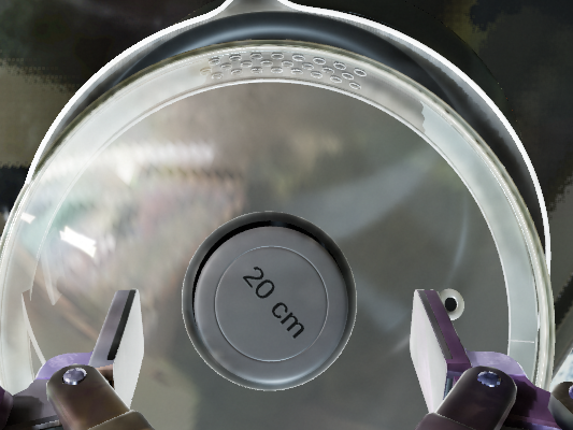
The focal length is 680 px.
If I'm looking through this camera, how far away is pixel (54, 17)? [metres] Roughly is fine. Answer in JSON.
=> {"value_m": 0.33}
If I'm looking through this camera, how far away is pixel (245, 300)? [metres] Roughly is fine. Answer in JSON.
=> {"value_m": 0.19}
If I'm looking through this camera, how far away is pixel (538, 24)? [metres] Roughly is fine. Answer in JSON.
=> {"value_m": 0.34}
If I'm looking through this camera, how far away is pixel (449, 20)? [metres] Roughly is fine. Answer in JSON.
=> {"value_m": 0.34}
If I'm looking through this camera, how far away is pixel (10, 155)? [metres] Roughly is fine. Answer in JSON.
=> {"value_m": 0.35}
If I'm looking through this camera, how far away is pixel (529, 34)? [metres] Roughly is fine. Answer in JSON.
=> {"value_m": 0.34}
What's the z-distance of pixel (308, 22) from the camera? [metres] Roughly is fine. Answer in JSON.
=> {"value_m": 0.32}
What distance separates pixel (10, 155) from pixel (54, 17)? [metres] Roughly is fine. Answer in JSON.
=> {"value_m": 0.08}
